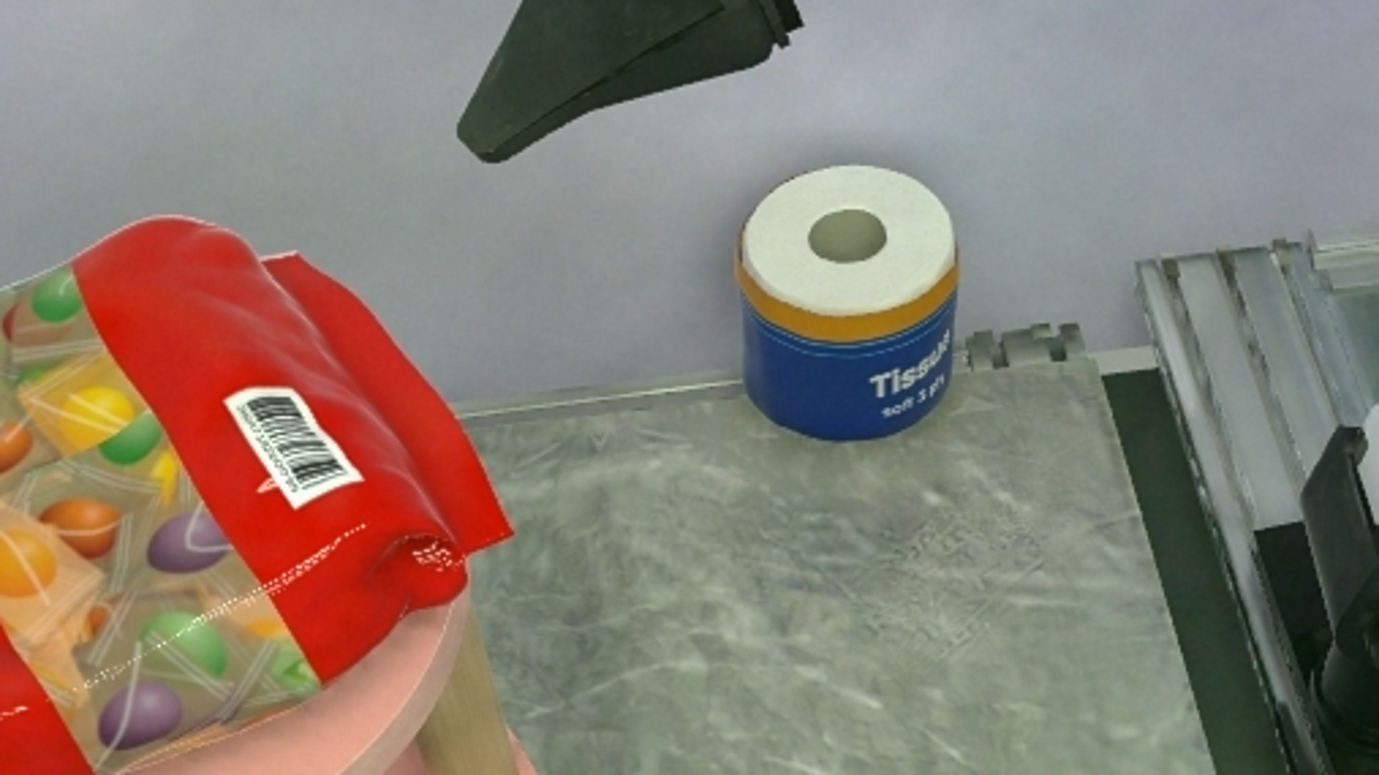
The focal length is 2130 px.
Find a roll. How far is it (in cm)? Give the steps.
Location: (811, 270)
Edges: (847, 166), (847, 443)
Apparent size = 443 − 166 = 277 px
True size ≈ 13.4 cm
Distance from the camera = focal length × true size ÷ apparent size = 2130 × 13.4 ÷ 277 = 103.0 cm
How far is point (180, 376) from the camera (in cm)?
52.8
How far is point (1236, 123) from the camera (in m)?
1.050
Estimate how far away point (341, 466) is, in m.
0.520
